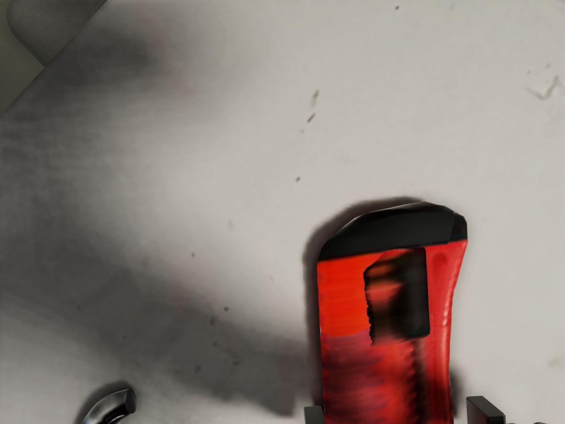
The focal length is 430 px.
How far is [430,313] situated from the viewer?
179mm

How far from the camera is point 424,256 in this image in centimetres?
17.2

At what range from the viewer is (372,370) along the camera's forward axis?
180mm

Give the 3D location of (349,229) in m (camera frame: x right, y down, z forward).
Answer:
(0.029, 0.007, 0.185)

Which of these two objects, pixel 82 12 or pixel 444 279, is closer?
pixel 444 279

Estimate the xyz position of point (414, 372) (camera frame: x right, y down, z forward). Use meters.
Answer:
(0.055, 0.066, 0.178)

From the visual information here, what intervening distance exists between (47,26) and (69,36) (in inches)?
1.56

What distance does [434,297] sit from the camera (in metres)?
0.18

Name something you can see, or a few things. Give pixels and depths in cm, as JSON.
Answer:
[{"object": "red utility knife", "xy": [400, 350], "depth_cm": 17.7}]

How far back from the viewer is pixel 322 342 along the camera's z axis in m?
0.19

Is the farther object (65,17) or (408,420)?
(65,17)

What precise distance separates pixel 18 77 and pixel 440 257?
1.11 metres

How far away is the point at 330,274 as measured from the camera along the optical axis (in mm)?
185

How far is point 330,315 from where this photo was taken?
186 mm

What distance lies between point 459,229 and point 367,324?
5.5cm

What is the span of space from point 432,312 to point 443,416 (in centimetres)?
4.4

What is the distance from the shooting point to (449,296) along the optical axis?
181 mm

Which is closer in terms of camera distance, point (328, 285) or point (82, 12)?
point (328, 285)
